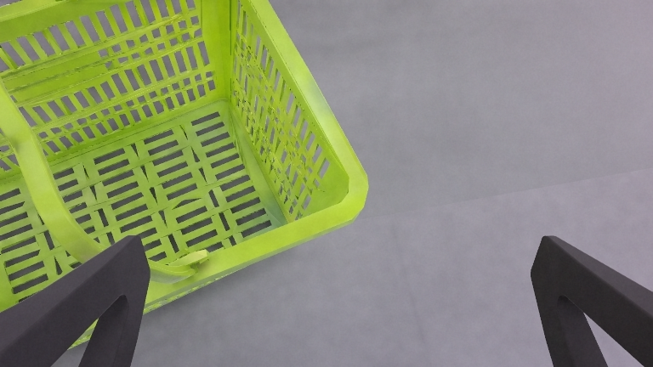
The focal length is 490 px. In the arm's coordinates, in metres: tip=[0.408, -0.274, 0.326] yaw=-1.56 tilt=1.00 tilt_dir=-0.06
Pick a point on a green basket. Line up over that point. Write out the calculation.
Green basket: at (347, 177)
Spot straight below the gripper: (286, 342)
Gap right in the picture ≈ 0.032 m
Gap up in the picture ≈ 0.099 m
Picture right, in the arm's axes = (cos(yaw), sin(yaw)) = (cos(-1.56), sin(-1.56)) = (0.011, -1.000)
Picture up, in the arm's axes = (-sin(yaw), cos(yaw)) = (1.000, 0.011)
Move = gap right · picture right + gap up · picture up = 0.032 · (0.011, -1.000) + 0.099 · (1.000, 0.011) = (0.099, -0.031) m
Goal = tip + move = (0.408, -0.274) + (0.099, -0.031) = (0.507, -0.305) m
Length of the move = √(0.099² + (-0.031)²) = 0.104 m
Lined up before the move (within 0.02 m)? 0.104 ≥ 0.02, so no
